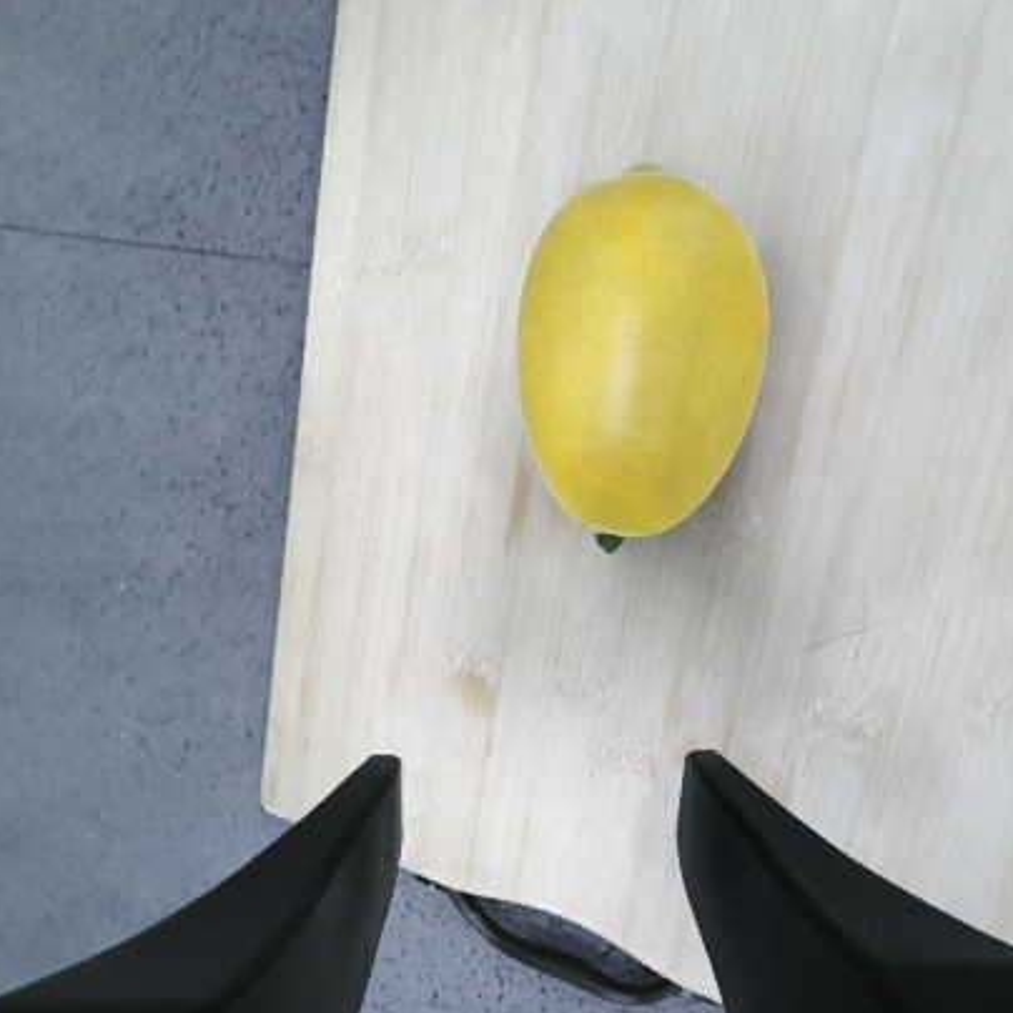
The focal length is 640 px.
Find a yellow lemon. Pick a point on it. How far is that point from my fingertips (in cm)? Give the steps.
Where the fingertips would meet: at (542, 792), depth ~ 12.0 cm
Yellow lemon: at (650, 304), depth ~ 13.0 cm
Forward = object depth - fingertip depth = 13.0 - 12.0 = 1.0 cm
Right of the fingertips ~ 2.1 cm
Down from the fingertips ~ -9.6 cm
Straight-line distance = sqrt(forward**2 + right**2 + down**2) = sqrt(1.0**2 + 2.1**2 + (-9.6)**2) = 9.9 cm
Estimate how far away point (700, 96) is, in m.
0.180
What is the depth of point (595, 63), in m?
0.189
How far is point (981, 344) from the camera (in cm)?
16.4
